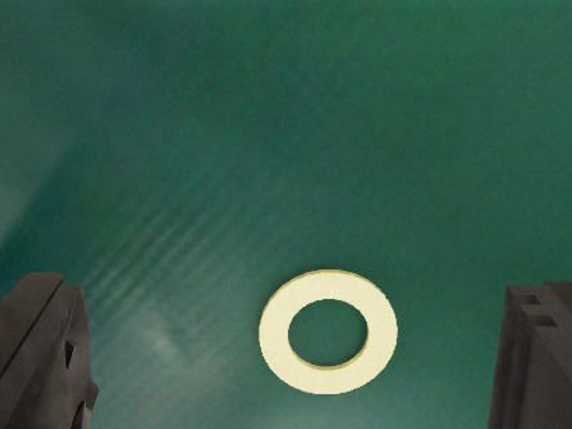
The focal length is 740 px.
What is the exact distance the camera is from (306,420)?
13.5cm

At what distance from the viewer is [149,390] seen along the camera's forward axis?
132 millimetres

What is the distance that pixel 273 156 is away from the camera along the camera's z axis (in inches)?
4.62

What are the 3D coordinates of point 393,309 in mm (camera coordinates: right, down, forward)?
(18, 16, 127)

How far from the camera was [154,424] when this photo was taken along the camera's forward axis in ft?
0.440

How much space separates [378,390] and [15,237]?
68mm

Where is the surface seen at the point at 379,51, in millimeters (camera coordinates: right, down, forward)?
(14, -25, 112)

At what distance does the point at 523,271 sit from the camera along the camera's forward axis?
0.412 ft

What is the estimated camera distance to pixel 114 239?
121 mm

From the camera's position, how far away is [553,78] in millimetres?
114

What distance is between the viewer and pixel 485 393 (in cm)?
13.4

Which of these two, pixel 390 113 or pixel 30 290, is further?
pixel 390 113

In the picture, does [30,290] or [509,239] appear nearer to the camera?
[30,290]

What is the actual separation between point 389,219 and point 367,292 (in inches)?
0.51

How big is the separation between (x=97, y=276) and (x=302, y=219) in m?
0.036
